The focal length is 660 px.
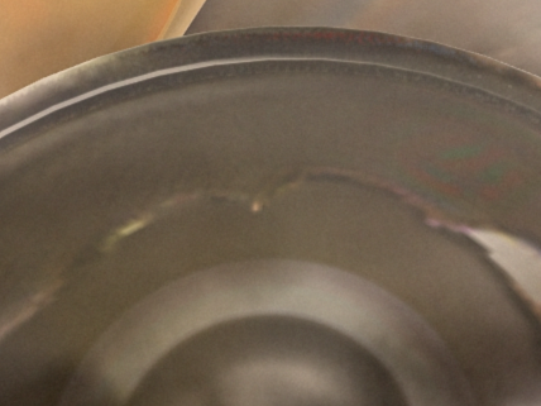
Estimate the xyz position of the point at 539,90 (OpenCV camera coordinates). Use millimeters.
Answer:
(31, -13, 77)

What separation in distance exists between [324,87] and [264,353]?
63mm

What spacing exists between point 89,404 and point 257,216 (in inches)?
1.89

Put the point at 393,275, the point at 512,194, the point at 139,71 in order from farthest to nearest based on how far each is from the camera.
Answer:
the point at 393,275 > the point at 512,194 > the point at 139,71

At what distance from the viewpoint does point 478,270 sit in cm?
10.9

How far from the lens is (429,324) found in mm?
121

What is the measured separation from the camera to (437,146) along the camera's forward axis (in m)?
0.09

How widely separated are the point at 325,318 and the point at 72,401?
4.9 cm

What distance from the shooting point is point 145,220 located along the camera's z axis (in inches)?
4.07

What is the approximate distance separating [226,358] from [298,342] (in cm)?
1.4

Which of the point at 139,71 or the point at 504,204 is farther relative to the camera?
the point at 504,204

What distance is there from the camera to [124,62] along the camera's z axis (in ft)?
0.24

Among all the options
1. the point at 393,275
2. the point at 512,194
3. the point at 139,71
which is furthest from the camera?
the point at 393,275

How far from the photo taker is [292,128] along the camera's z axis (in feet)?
0.29

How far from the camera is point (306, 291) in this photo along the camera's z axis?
122mm

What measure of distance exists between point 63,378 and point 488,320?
0.07 metres

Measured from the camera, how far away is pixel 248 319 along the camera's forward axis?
0.12 m

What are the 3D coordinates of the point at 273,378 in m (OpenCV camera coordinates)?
(0.001, 0.034, 0.127)

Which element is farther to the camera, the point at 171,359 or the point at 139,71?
the point at 171,359

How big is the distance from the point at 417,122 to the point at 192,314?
5.8 cm

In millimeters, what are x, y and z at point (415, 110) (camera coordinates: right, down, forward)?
(18, -11, 83)

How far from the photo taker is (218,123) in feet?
0.28
